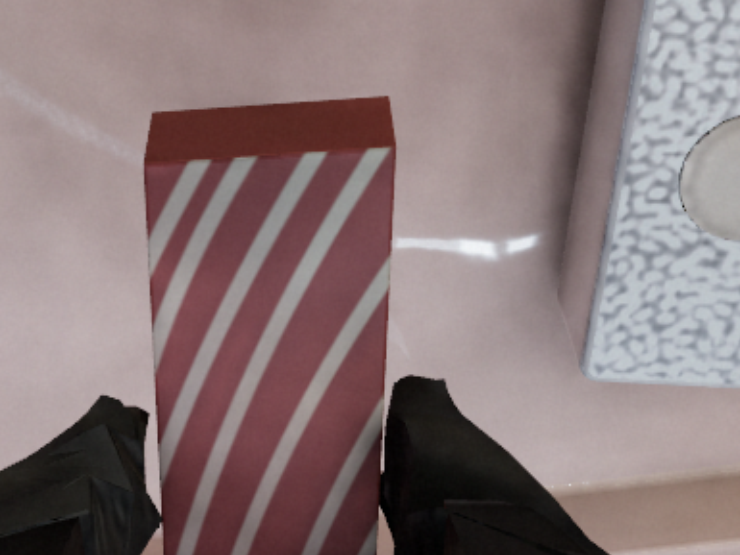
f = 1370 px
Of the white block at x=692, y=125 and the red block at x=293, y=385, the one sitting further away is the white block.
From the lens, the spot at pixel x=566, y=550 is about 4.9 in away.
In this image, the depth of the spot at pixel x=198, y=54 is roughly 8.0 in.
